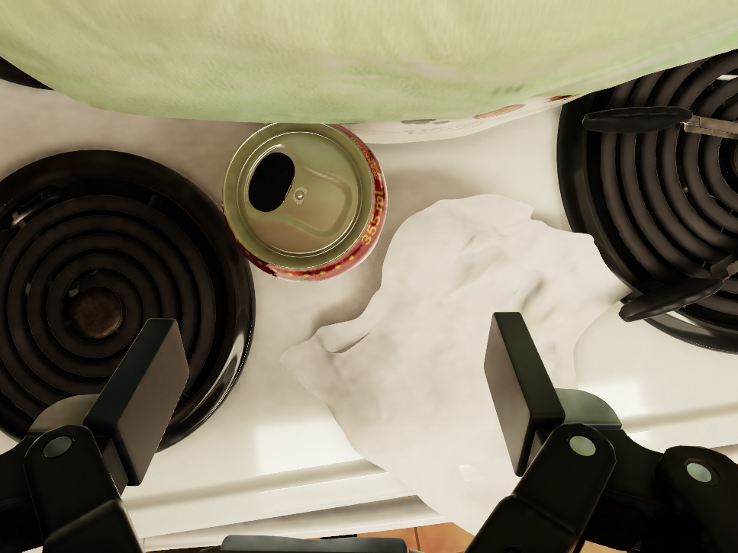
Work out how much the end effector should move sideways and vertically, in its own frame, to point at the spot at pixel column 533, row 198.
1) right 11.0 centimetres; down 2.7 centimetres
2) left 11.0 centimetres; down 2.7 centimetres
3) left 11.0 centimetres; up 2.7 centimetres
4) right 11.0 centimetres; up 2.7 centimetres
1
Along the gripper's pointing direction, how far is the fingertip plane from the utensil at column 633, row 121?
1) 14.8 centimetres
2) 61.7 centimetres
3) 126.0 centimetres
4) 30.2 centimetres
1
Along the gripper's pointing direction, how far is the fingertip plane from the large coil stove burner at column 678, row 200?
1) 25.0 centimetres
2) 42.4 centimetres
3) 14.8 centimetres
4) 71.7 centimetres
3
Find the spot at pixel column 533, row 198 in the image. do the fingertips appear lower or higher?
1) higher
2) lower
2
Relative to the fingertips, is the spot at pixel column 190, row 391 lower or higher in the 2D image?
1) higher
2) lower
2
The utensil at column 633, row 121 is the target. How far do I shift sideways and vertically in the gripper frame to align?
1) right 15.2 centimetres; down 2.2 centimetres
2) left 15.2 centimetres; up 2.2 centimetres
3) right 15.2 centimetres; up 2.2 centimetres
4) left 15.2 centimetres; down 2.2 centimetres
3
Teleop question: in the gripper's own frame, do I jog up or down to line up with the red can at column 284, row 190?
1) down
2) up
1
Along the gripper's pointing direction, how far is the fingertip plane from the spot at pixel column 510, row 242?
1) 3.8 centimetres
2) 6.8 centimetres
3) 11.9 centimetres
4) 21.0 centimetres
3
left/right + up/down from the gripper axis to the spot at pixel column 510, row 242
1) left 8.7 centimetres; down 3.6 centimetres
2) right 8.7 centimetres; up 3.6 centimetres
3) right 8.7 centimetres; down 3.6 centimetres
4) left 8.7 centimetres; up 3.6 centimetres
3
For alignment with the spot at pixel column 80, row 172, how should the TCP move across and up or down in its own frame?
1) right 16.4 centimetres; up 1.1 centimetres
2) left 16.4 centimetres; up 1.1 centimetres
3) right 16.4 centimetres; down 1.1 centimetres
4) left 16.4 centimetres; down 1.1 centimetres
4
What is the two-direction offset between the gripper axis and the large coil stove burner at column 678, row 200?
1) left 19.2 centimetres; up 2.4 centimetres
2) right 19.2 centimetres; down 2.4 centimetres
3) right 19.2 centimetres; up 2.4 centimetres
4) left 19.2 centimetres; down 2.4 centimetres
2
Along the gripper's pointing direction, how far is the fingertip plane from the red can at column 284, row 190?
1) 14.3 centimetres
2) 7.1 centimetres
1
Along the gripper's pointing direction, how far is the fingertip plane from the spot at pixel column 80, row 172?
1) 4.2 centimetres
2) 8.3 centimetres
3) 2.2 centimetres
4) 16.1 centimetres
4
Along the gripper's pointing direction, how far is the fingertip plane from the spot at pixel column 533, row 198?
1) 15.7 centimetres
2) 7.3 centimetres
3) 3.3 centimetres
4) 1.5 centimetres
1
